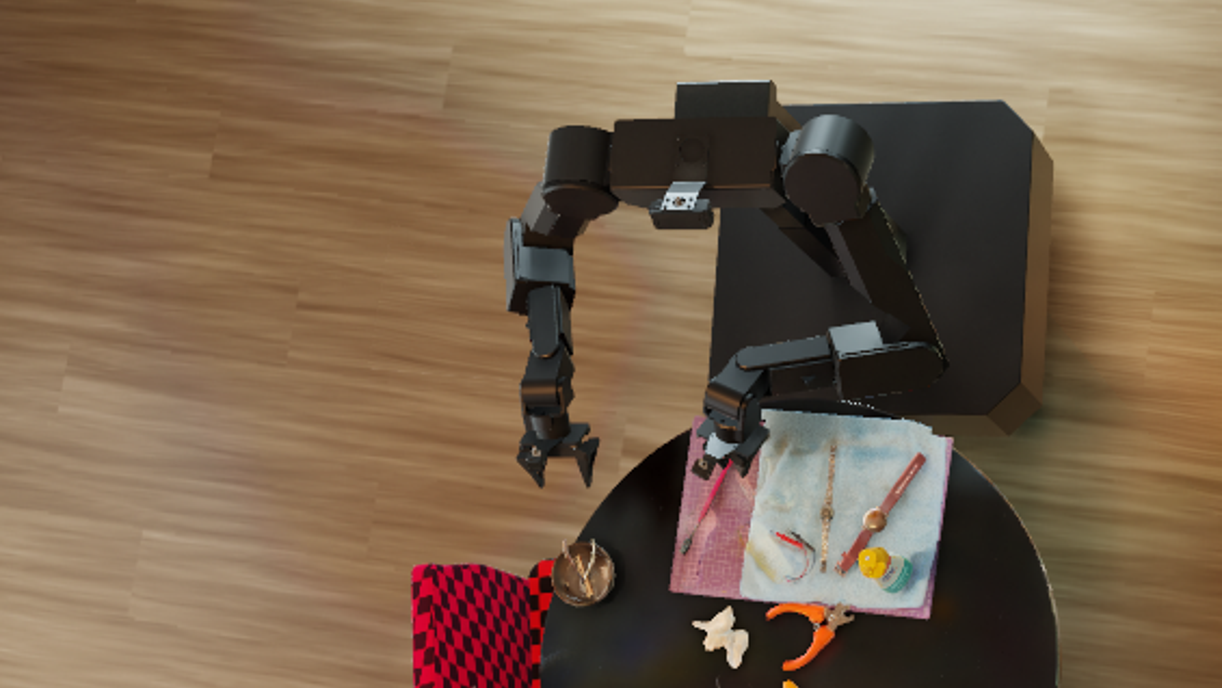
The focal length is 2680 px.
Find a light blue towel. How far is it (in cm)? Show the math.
Location: (883, 448)
Endpoints: (835, 605), (853, 415)
Span in the image = √((853 − 835)² + (605 − 415)²) = 191 px
True span ≈ 31.8 cm
Distance from the camera = focal length × true span / span in the image = 2680 × 31.8 / 191 = 446.2 cm
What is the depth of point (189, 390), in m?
5.661
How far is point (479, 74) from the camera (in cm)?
562.8
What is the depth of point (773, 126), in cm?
402.7
